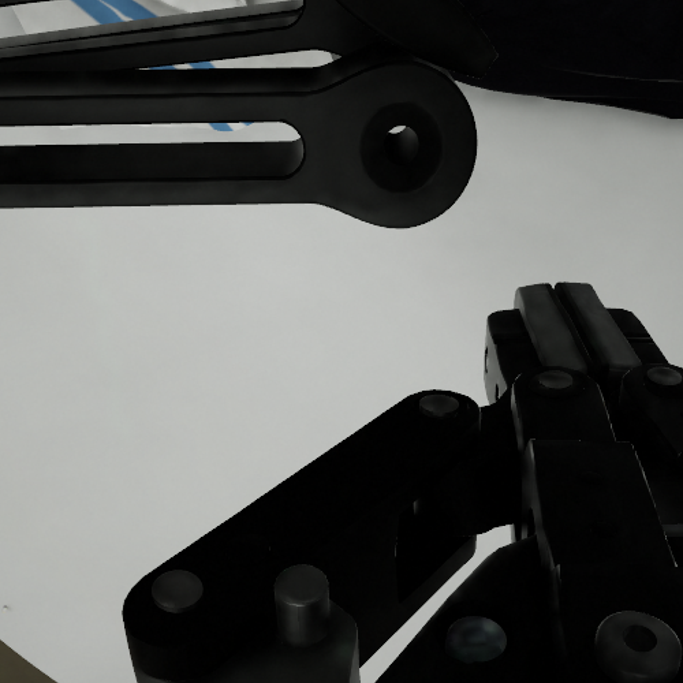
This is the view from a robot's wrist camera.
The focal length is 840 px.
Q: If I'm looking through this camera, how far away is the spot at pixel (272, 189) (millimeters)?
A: About 132 mm
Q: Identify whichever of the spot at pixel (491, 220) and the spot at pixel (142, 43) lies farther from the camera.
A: The spot at pixel (491, 220)
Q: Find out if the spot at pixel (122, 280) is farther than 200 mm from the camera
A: Yes
